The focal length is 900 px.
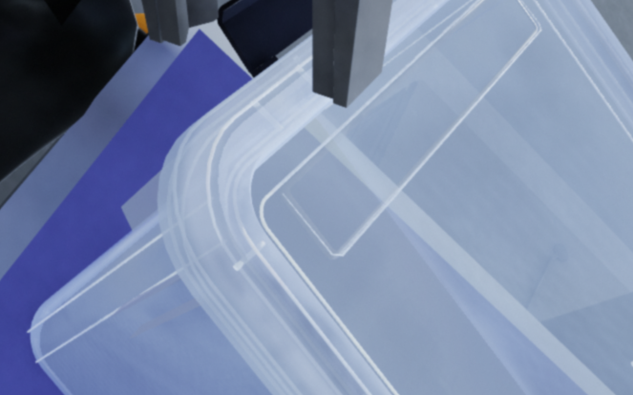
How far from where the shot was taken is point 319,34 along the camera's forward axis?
0.255 meters

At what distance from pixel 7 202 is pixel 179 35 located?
0.579 ft

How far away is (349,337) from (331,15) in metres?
0.105

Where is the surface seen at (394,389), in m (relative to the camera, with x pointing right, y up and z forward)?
(0.026, -0.063, 0.295)

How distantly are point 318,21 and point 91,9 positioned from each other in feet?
0.862

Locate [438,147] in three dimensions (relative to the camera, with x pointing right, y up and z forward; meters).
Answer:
(0.048, 0.020, 0.353)

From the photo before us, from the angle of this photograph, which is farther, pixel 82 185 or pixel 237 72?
pixel 237 72

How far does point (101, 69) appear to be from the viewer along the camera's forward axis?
1.573 ft

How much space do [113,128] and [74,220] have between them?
59mm

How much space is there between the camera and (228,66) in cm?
54.0

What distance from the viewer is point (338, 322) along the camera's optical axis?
29.1 centimetres

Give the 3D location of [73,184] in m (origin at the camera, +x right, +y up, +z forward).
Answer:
(-0.120, 0.006, 0.446)

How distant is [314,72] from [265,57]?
71 mm

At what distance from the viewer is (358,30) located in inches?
9.74

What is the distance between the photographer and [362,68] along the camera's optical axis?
26.3 centimetres

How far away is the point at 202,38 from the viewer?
1.756 feet

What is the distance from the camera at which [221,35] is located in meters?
0.545

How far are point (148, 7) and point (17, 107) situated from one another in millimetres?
170

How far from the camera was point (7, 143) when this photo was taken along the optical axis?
0.423 m
